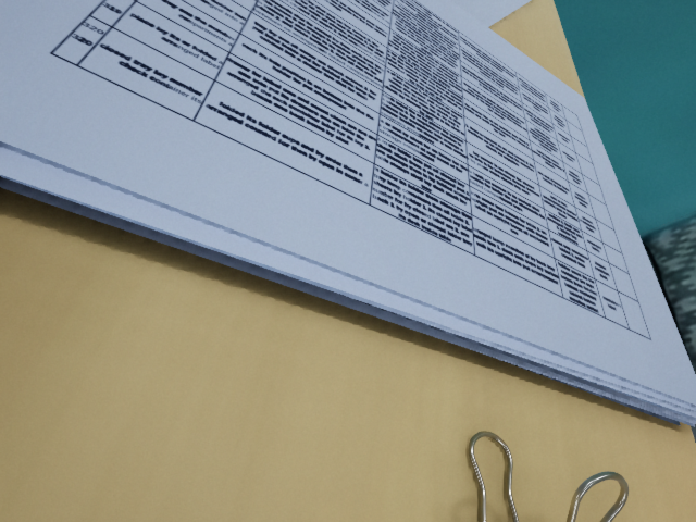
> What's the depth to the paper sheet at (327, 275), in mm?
It's roughly 110 mm from the lens.
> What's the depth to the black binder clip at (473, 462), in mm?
It's roughly 118 mm from the lens.
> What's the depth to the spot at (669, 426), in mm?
It's roughly 180 mm from the lens.
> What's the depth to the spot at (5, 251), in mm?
It's roughly 86 mm from the lens.
